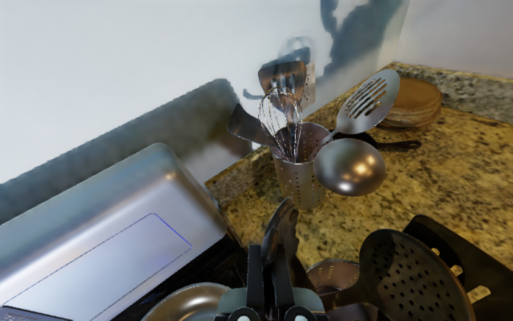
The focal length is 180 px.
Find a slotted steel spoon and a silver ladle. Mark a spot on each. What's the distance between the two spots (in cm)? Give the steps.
Slotted steel spoon: pixel (370, 122), depth ≈ 24.8 cm
Silver ladle: pixel (345, 176), depth ≈ 21.8 cm
Offset in the image plane ≈ 8.9 cm
Depth offset = 24.8 - 21.8 = 3.0 cm
Total distance = sqrt(offset in the image plane^2 + depth offset^2) = sqrt(8.9^2 + 3.0^2) = 9.4 cm
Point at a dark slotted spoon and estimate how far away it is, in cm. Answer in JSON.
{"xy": [388, 267], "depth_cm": 16.4}
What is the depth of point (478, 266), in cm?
11.2
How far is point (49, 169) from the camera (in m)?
0.268
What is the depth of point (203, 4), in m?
0.265
